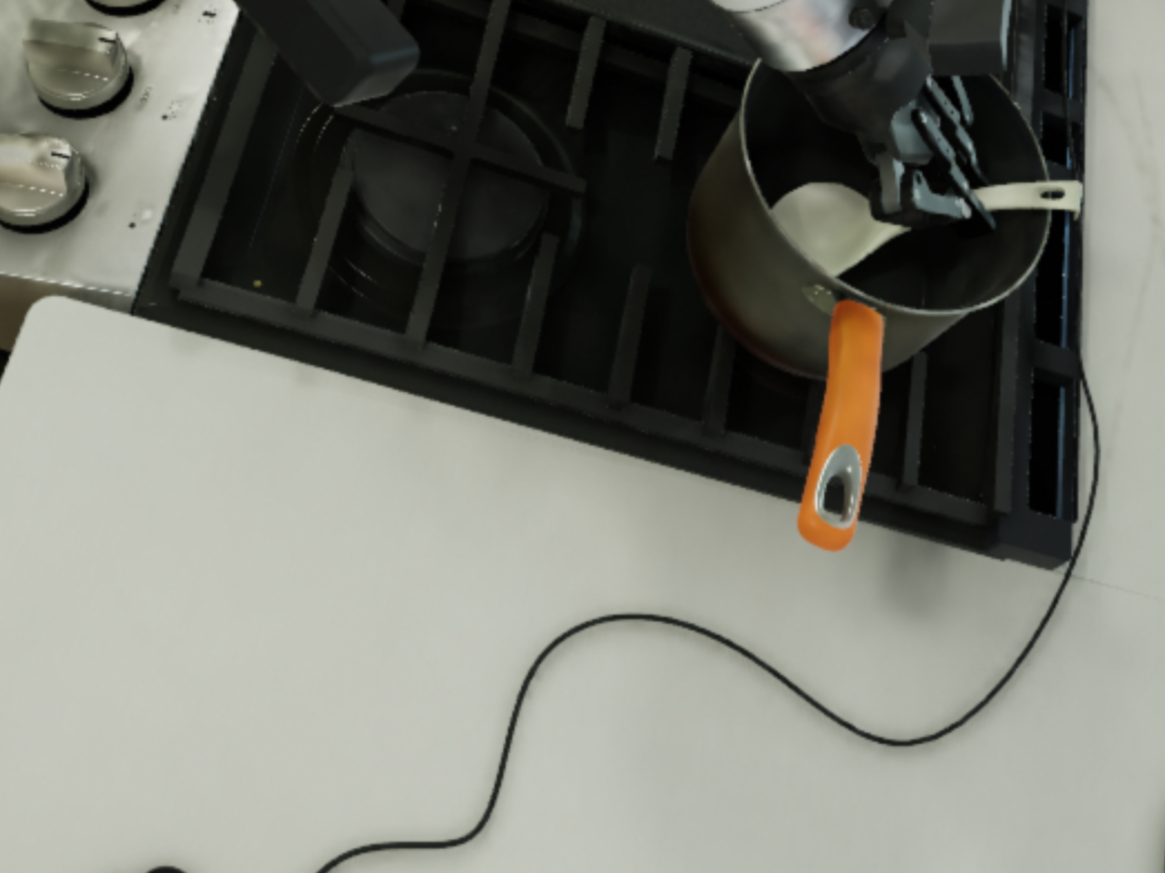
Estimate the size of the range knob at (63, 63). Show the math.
Real size ≈ 5.2 cm
Endpoints: (27, 61), (128, 69)
Size in the image = √((128 - 27)² + (69 - 61)²) = 101 px
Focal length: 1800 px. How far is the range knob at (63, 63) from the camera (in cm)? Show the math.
Depth = focal length × real size / size in the image = 1800 × 5.2 / 101 = 92.7 cm
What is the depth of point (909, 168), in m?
0.99
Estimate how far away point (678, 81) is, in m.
1.12
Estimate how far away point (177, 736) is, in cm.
84.3
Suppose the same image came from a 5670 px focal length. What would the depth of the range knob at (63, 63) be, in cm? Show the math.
Depth = focal length × real size / size in the image = 5670 × 5.2 / 101 = 291.9 cm
